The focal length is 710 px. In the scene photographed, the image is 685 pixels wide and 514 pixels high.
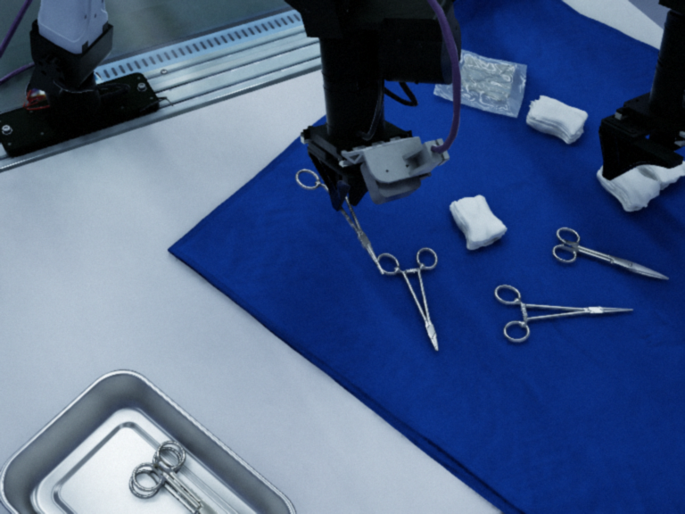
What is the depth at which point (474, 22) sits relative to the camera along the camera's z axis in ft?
3.583

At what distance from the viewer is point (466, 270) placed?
83.1 centimetres

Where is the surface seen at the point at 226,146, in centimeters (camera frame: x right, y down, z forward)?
(-14.9, -14.2, 91.5)

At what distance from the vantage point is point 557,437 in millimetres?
721

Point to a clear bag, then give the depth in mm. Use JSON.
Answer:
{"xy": [482, 85], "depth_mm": 1002}

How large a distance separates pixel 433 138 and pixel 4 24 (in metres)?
0.629

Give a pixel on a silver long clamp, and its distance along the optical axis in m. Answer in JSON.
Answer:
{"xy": [579, 310], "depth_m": 0.808}

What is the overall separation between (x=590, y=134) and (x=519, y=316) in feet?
1.082

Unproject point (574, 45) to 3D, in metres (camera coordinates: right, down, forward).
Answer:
(0.358, -0.325, 1.090)

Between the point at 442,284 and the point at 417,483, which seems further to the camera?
the point at 442,284

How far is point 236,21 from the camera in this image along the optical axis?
1.052 m

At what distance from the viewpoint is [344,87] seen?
25.67 inches

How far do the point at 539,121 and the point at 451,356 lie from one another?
381mm

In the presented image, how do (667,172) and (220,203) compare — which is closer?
(220,203)

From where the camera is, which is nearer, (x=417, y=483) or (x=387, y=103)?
(x=417, y=483)

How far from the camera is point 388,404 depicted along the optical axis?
28.49 inches

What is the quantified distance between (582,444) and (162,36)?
776 millimetres

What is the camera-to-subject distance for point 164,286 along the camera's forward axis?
787mm

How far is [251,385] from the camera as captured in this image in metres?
0.728
